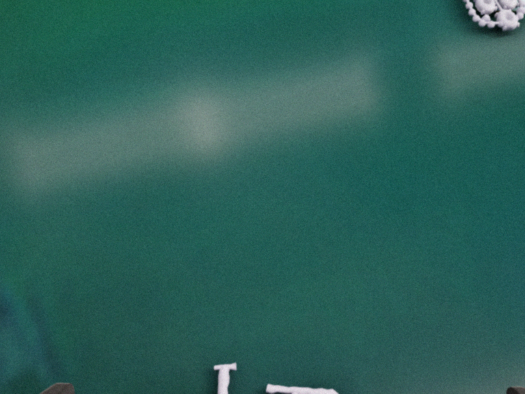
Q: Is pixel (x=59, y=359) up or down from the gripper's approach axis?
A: down
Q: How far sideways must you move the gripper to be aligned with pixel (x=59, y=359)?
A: left 62 mm
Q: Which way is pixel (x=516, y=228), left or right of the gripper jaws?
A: right
